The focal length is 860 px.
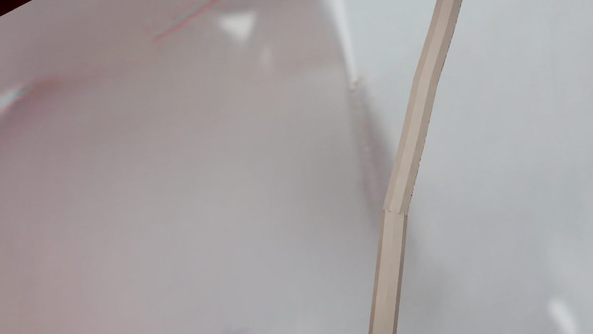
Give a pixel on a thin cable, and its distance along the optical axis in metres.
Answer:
[394, 196], 0.217 metres

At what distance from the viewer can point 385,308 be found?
0.681 feet

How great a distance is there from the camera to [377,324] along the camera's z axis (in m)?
0.21

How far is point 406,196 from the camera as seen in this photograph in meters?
0.22

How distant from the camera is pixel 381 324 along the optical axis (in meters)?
0.21

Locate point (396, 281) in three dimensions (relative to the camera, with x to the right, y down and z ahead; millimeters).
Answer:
(25, 28, 211)

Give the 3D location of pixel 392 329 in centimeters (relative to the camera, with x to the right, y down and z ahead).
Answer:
(2.3, 3.9, 20.7)

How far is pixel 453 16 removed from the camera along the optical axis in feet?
0.72

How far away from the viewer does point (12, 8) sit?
1.413ft

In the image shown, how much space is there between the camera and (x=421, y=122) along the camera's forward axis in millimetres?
219

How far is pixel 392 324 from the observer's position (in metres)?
0.21
